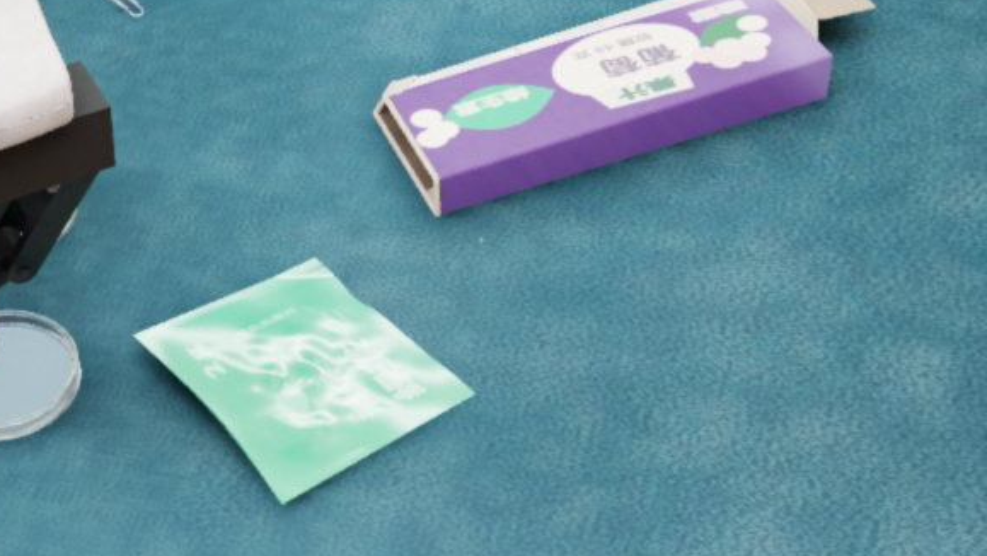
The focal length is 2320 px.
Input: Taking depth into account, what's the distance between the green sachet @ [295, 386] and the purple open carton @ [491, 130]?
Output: ~15 cm
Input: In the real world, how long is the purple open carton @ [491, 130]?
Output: ~22 cm
